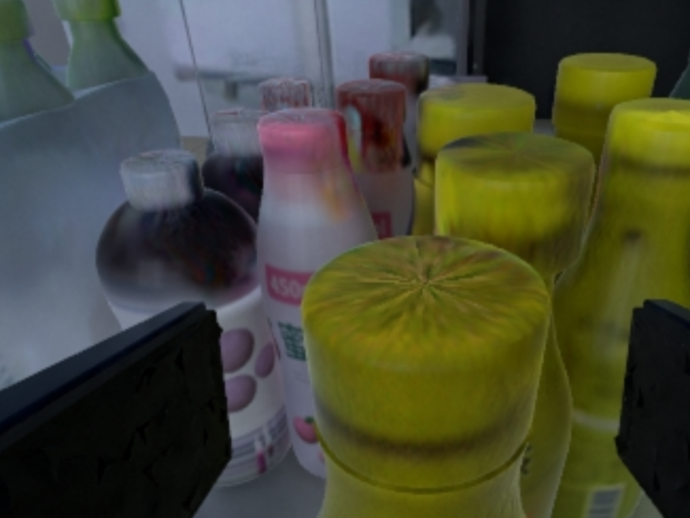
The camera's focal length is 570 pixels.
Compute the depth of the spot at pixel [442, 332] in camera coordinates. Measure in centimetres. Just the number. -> 8.3
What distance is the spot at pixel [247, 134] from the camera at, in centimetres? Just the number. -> 31.3
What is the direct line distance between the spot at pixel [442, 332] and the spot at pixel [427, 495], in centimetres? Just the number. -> 3.0
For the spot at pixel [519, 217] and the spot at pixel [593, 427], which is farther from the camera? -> spot at pixel [593, 427]
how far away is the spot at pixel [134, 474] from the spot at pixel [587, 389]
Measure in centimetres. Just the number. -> 21.3
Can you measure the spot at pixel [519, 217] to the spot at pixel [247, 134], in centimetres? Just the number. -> 20.0
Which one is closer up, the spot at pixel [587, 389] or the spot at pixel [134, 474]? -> spot at pixel [134, 474]
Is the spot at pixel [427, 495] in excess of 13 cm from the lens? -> no
